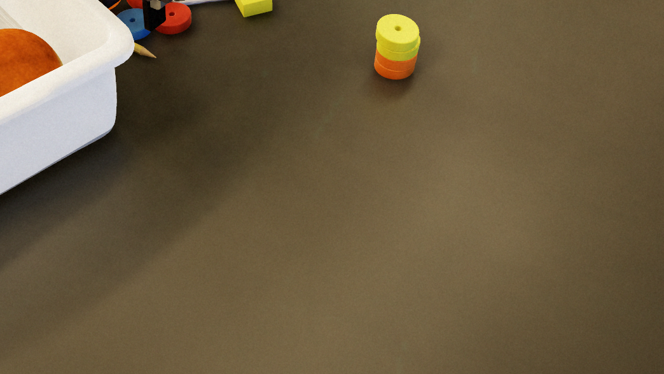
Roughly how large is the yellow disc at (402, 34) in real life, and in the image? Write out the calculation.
Actual span ≈ 3.4 cm
Edge pixels: (376, 29), (418, 37)
Span in the image = √((418 - 376)² + (37 - 29)²) = 43 px
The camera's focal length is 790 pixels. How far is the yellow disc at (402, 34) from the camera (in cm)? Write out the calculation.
Depth = focal length · actual span / span in the image = 790 · 3.4 / 43 = 62.5 cm
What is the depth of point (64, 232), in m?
0.551
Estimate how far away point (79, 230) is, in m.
0.552
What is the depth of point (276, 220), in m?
0.557
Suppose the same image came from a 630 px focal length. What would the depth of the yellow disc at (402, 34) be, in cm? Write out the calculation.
Depth = focal length · actual span / span in the image = 630 · 3.4 / 43 = 49.8 cm
